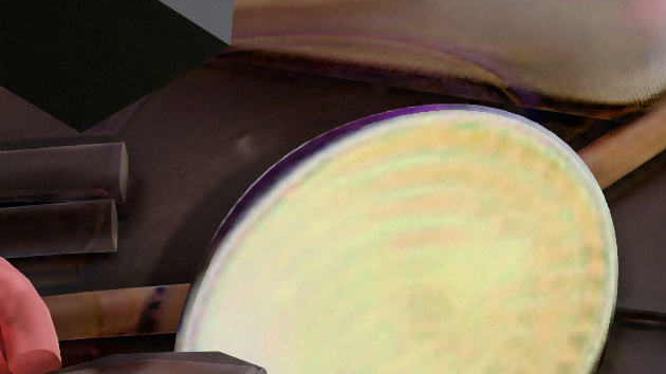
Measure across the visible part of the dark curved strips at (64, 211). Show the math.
Real span ~ 2.2 cm
Edge pixels: (60, 146), (67, 253)
Span in pixels = sqrt((67 - 60)**2 + (253 - 146)**2) = 107 px
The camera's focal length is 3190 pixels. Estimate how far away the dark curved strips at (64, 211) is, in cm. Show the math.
Distance = focal length * real span / span in pixels = 3190 * 2.2 / 107 = 65.6 cm
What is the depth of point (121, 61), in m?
0.345
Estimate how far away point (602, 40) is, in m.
0.616
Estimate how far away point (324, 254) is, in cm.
57.7
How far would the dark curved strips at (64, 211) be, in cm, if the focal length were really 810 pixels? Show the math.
Distance = focal length * real span / span in pixels = 810 * 2.2 / 107 = 16.7 cm
